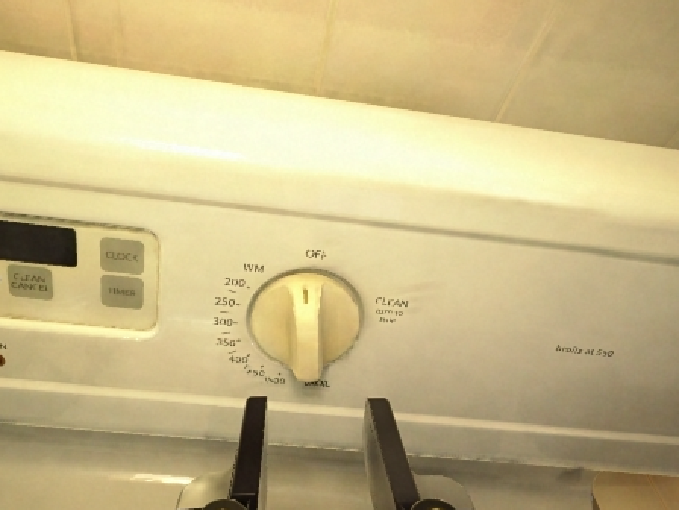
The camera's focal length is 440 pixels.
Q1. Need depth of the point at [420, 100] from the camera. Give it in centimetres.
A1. Its depth is about 26.0 centimetres.

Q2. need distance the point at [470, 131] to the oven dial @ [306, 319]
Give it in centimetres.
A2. It's about 11.9 centimetres.

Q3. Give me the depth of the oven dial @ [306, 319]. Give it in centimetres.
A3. I'd say 18.5 centimetres.

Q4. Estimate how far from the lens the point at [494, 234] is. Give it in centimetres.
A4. Looks like 20.0 centimetres.

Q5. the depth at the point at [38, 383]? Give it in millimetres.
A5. Depth: 203 millimetres.

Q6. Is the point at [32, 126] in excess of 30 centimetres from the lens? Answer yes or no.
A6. No.

